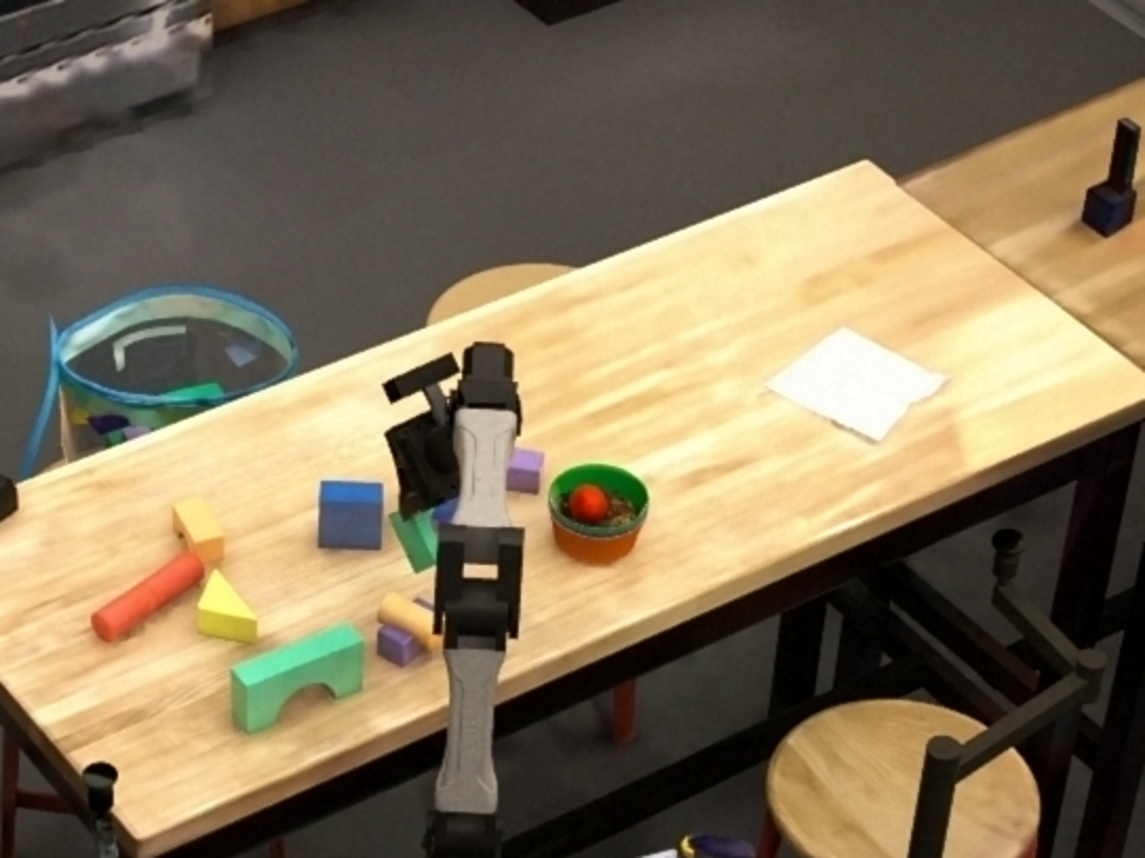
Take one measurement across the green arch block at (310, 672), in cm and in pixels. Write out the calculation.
Actual size ≈ 16.1 cm
Edges: (232, 704), (364, 651)
Apparent size = √((364 − 232)² + (704 − 651)²) = 142 px
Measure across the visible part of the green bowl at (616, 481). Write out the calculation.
Actual size ≈ 11.9 cm
Edges: (548, 498), (649, 498)
Apparent size = 649 − 548 = 101 px
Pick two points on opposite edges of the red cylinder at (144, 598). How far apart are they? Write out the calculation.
Actual size ≈ 15.6 cm
Edges: (94, 632), (201, 560)
Apparent size = √((201 − 94)² + (632 − 560)²) = 129 px
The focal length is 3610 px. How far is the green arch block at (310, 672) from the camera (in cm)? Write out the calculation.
Depth = focal length × actual size / apparent size = 3610 × 16.1 / 142 = 409.3 cm
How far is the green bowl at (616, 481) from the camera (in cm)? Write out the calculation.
Depth = focal length × actual size / apparent size = 3610 × 11.9 / 101 = 425.3 cm
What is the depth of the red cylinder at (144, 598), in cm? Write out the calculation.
Depth = focal length × actual size / apparent size = 3610 × 15.6 / 129 = 436.6 cm
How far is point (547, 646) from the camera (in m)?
4.165
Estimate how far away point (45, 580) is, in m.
4.215
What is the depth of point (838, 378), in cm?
455.6
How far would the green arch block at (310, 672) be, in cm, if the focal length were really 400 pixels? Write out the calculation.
Depth = focal length × actual size / apparent size = 400 × 16.1 / 142 = 45.4 cm
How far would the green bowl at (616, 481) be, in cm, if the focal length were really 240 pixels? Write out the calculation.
Depth = focal length × actual size / apparent size = 240 × 11.9 / 101 = 28.3 cm
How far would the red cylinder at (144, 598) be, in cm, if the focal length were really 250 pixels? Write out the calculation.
Depth = focal length × actual size / apparent size = 250 × 15.6 / 129 = 30.2 cm
